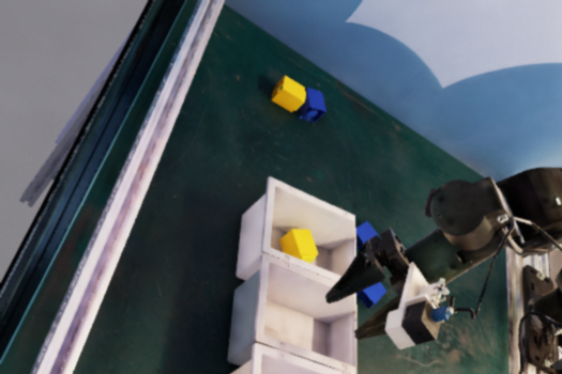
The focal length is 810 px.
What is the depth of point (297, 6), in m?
1.380
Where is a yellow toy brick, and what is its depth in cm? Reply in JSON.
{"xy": [287, 92], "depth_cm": 125.0}
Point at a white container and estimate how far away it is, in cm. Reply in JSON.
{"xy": [288, 321], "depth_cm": 105.0}
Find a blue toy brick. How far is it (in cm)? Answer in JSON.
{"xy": [313, 99], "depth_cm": 127.9}
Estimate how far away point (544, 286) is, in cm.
144.4
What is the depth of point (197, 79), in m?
1.187
